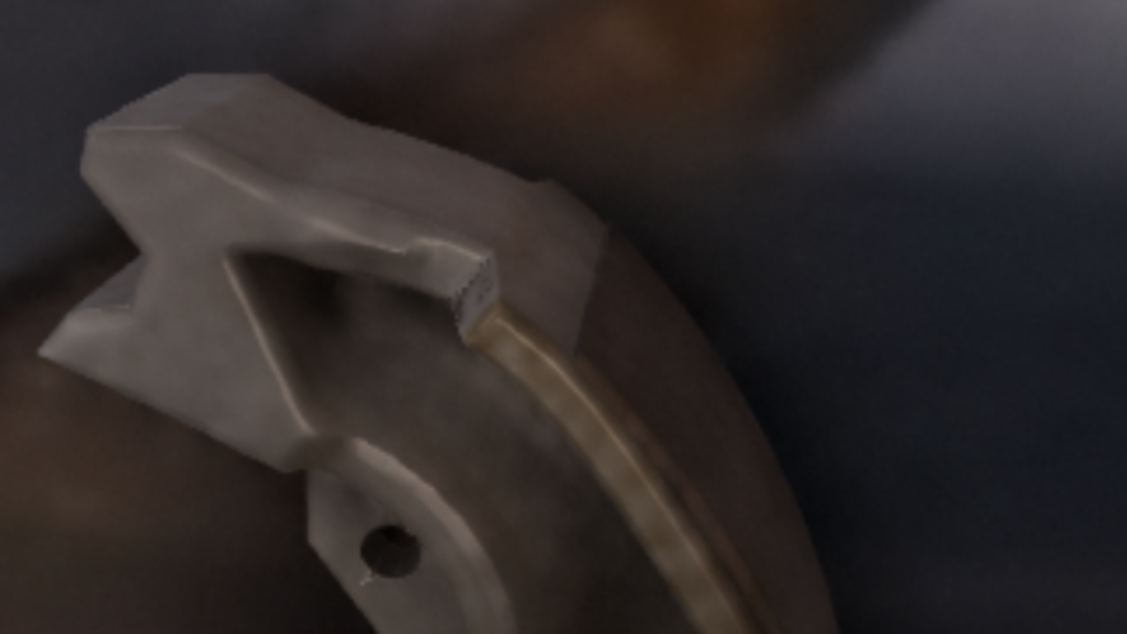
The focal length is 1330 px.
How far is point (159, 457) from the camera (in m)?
0.100
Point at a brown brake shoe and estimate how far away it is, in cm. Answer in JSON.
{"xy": [316, 243], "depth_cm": 7.1}
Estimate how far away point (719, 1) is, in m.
0.087
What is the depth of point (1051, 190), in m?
0.090
